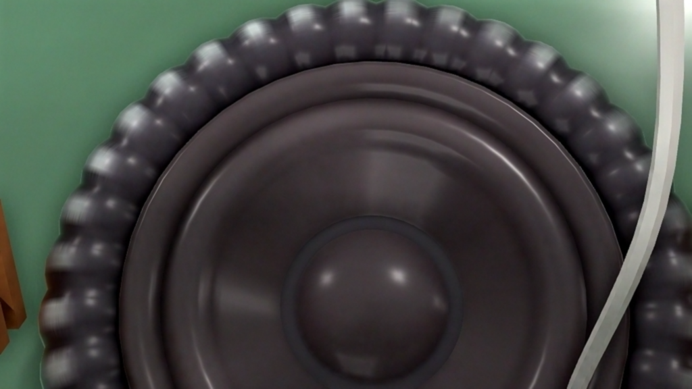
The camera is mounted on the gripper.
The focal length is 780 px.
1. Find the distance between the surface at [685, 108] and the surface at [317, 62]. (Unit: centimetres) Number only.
5.0
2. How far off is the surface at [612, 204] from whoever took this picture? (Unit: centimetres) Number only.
6.9
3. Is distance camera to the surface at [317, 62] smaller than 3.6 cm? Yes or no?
No.
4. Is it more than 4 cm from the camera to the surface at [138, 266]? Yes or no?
Yes.
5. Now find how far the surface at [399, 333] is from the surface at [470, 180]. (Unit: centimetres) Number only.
1.6
